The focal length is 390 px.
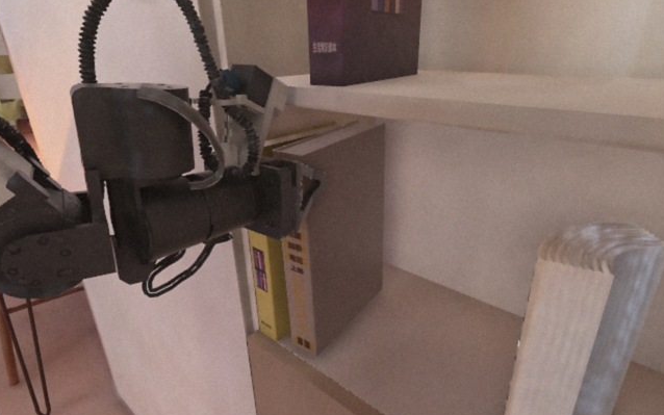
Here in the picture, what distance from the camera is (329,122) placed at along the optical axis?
57.3cm

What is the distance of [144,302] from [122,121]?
0.708 m

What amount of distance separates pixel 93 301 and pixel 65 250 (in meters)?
1.142

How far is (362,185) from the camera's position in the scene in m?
0.510

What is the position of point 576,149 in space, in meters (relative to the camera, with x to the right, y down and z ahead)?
(0.293, -0.070, 0.464)

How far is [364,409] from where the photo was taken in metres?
0.438

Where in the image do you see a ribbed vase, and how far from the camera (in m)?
(591, 323), 0.309 m

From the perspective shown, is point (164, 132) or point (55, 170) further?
point (55, 170)

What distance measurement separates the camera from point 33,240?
0.234 meters

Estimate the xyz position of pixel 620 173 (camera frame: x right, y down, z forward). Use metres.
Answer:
(0.330, -0.039, 0.440)

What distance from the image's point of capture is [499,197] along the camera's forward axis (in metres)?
0.546

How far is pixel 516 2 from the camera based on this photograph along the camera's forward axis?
46.2cm

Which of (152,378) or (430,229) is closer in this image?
(430,229)

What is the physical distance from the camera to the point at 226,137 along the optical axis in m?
0.343

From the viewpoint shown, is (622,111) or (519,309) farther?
(519,309)

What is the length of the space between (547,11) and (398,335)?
442mm

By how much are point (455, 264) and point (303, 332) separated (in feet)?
0.903

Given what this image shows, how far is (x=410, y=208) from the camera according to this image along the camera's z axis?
0.656 meters
